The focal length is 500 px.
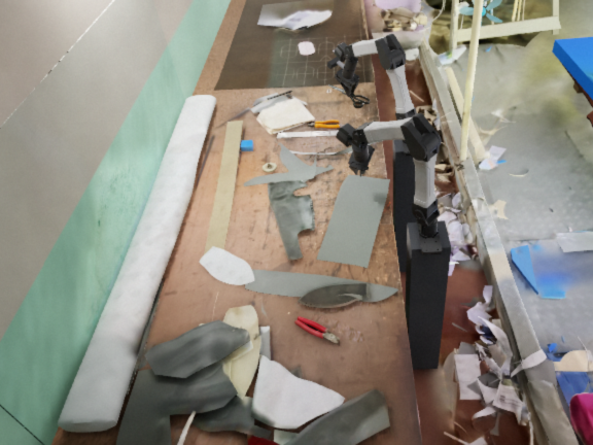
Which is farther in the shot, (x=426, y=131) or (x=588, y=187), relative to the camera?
(x=588, y=187)

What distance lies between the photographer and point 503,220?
298.5 centimetres

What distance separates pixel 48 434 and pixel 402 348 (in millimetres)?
1009

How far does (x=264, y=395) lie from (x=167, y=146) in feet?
4.57

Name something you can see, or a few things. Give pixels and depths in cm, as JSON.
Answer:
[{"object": "white scrap", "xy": [270, 397], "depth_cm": 140.5}, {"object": "dark grey offcut", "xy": [210, 392], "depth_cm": 143.5}, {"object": "long white roll", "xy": [89, 405], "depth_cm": 141.2}]

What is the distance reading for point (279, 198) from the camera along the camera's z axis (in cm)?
206.1

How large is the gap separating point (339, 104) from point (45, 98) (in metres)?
1.44

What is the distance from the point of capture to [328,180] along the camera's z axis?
2.11m

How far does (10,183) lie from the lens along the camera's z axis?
1.33 metres

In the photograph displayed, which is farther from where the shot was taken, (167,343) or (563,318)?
(563,318)

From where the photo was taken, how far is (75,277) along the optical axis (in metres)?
1.59

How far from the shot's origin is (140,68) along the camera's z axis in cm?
215.8

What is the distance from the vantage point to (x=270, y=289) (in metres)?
1.71

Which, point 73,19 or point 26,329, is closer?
point 26,329

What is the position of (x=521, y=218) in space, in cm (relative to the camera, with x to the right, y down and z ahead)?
(137.2, -2.2, 297.8)

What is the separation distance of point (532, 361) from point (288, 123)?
155.5 cm

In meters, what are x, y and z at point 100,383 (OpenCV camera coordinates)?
(-0.553, 0.456, 1.458)

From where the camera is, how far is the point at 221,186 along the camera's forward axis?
216.2 cm
